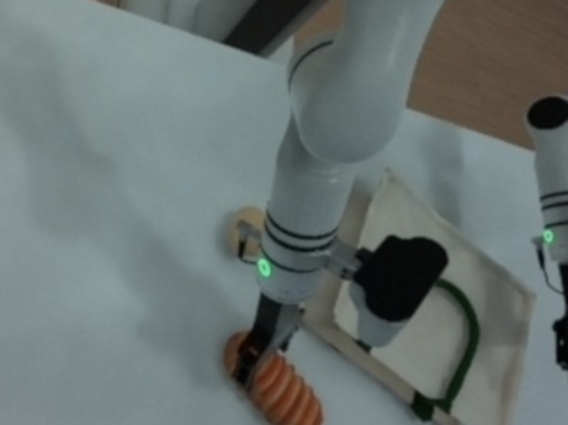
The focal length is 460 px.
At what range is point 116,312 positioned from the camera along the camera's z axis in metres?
0.480

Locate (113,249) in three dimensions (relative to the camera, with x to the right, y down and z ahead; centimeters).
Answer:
(-20.0, 4.3, 49.0)

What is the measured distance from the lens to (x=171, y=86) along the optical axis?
573mm

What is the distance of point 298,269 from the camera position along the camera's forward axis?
37.1cm

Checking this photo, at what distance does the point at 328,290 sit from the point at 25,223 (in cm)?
38.5

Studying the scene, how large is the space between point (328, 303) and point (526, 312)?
0.320 metres

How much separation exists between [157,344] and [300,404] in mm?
182

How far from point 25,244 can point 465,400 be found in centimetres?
58.7

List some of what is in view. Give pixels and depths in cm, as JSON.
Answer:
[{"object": "cream handbag", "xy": [476, 336], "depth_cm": 68.4}]

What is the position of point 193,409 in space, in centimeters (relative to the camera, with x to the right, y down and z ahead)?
(-11.0, 22.4, 51.0)

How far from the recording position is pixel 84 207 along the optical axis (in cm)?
48.0

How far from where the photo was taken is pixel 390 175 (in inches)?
26.95

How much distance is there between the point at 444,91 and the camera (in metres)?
2.132

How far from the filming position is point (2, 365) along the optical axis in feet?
1.332

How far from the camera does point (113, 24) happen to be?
54.2 cm
